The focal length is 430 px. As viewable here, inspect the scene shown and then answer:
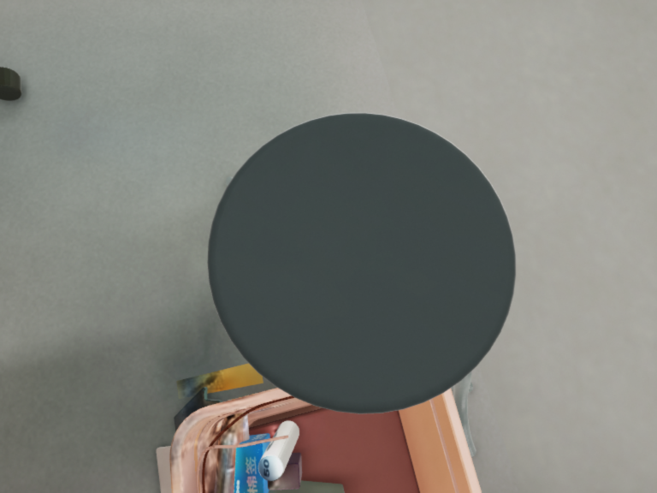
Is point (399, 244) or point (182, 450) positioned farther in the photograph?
point (182, 450)

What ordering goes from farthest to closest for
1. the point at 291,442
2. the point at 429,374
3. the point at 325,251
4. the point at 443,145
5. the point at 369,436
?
1. the point at 369,436
2. the point at 291,442
3. the point at 443,145
4. the point at 325,251
5. the point at 429,374

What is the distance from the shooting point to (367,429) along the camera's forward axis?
66.8cm

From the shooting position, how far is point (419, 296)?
0.400 meters

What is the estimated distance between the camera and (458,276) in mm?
406

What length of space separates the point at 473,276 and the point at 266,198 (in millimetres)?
212

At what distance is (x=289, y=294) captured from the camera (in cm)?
39.9

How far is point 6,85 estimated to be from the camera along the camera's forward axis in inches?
35.61

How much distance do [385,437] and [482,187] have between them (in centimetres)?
43.1

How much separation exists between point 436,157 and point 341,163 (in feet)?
0.318

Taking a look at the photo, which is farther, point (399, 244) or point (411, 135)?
point (411, 135)

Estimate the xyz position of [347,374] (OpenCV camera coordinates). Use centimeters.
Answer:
(1.7, 11.3, 38.1)

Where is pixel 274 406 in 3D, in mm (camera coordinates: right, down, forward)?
(-83, 243, 656)

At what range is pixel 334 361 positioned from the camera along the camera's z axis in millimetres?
384

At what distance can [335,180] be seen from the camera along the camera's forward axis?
1.408 ft

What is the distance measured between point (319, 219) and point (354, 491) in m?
0.456

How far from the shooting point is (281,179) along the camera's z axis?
428 millimetres

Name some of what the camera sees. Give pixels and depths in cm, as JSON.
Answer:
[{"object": "stool", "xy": [395, 312], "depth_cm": 39.6}]
